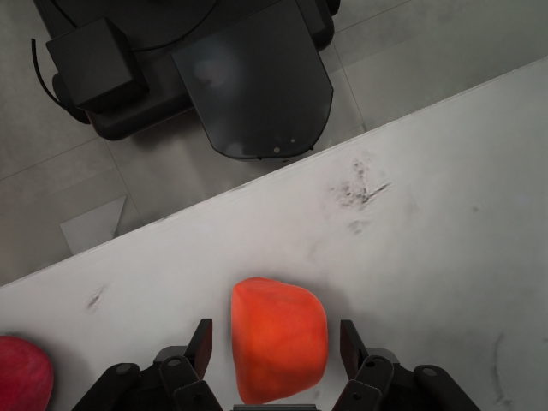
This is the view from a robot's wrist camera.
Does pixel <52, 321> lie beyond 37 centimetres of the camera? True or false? false
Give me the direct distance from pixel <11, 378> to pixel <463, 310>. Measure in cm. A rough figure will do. Best guess: 28 centimetres.
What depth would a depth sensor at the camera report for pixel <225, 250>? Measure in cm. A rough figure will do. Somewhere near 19 centimetres.
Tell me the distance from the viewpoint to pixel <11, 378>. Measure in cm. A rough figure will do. That's 17 centimetres.
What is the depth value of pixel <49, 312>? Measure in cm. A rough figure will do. About 19 centimetres from the camera.
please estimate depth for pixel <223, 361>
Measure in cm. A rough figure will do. About 20 centimetres from the camera.
